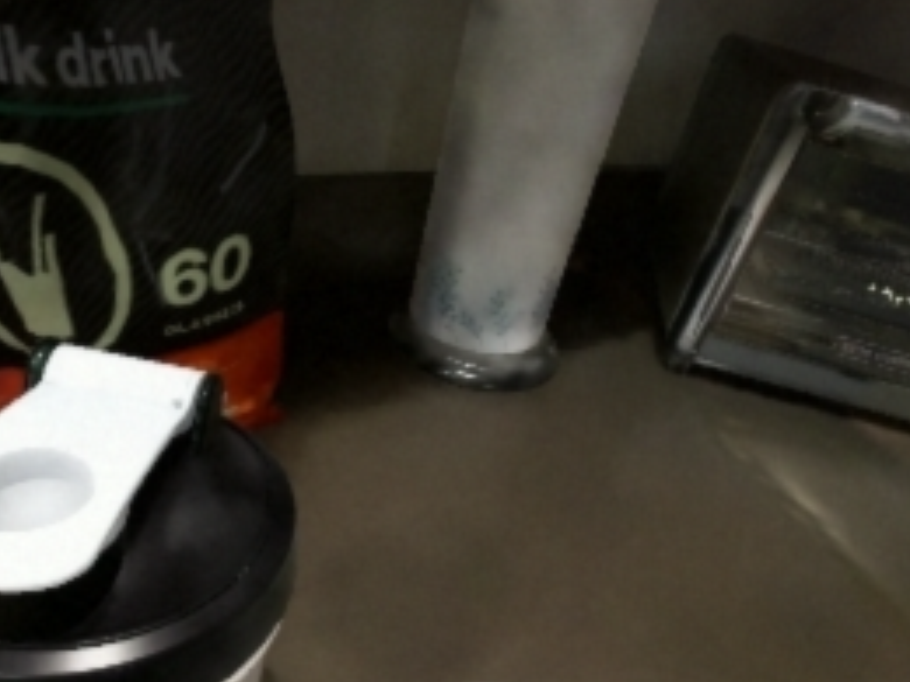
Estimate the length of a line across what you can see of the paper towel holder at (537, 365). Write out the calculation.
True size: about 15.3 cm
Edge pixels: (389, 332), (556, 371)
Apparent size = sqrt((556 - 389)^2 + (371 - 332)^2) = 171 px
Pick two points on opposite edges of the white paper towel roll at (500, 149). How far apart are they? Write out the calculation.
True size: about 11.6 cm
Edge pixels: (445, 132), (594, 179)
Apparent size = sqrt((594 - 445)^2 + (179 - 132)^2) = 156 px
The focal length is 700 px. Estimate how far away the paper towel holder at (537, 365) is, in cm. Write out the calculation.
Depth = focal length * true size / apparent size = 700 * 15.3 / 171 = 62.6 cm
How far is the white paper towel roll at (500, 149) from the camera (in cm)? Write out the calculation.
Depth = focal length * true size / apparent size = 700 * 11.6 / 156 = 52.1 cm
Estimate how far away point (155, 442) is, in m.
0.153
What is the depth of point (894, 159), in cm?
55.7
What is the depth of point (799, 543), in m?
0.540
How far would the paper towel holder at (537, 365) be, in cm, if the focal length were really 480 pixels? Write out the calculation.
Depth = focal length * true size / apparent size = 480 * 15.3 / 171 = 42.9 cm
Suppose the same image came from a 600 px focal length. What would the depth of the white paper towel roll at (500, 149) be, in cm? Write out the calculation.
Depth = focal length * true size / apparent size = 600 * 11.6 / 156 = 44.6 cm
